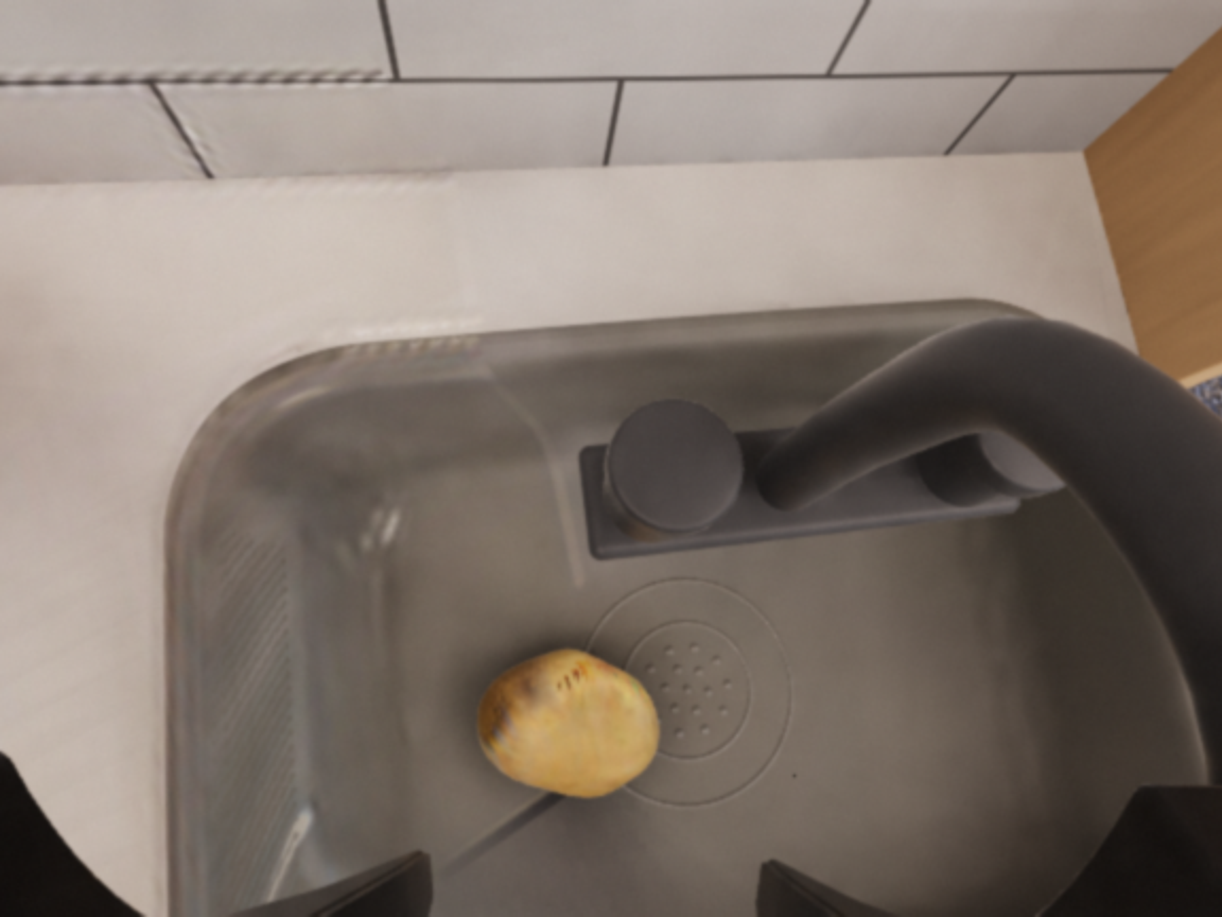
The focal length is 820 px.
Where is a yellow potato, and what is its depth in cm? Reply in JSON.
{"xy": [565, 744], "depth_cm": 20.9}
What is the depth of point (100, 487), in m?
0.18
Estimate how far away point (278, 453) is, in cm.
20.7
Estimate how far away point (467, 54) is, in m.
0.17
